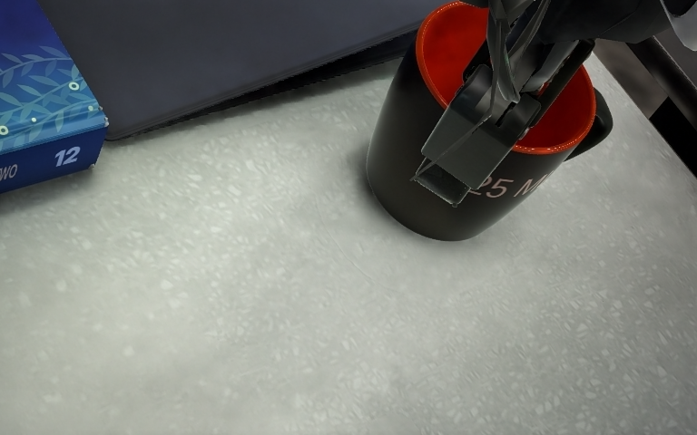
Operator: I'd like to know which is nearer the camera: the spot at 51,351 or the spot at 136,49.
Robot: The spot at 51,351
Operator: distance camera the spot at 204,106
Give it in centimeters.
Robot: 61.1cm
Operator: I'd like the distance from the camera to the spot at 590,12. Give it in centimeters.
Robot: 44.2cm
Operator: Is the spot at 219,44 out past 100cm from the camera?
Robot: No
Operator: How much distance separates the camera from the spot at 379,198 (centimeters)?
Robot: 62.5cm
